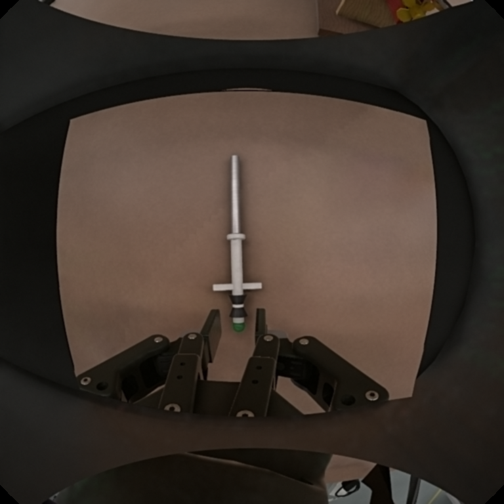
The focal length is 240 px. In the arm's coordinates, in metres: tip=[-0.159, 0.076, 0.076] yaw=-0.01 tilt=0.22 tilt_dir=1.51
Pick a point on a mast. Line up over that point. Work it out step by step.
Mast: pixel (237, 325)
Spot straight below the gripper: (240, 315)
Error right in the image ≈ -0.003 m
Error up in the image ≈ -0.008 m
Image right, in the arm's axes = (cos(yaw), sin(yaw)) = (cos(-0.01), sin(-0.01)) = (1.000, -0.010)
Image up, in the arm's axes = (-sin(yaw), cos(yaw)) = (0.010, 1.000)
Move = error right × image right + error up × image up = -0.003 × (1.000, -0.010) + (-0.008) × (0.010, 1.000) = (-0.003, -0.008) m
Goal = tip + move = (-0.159, 0.076) + (-0.003, -0.008) = (-0.162, 0.068) m
Length of the move = √((-0.003)² + (-0.008)²) = 0.009 m
Lined up before the move (within 0.02 m)? 0.009 < 0.02, so yes
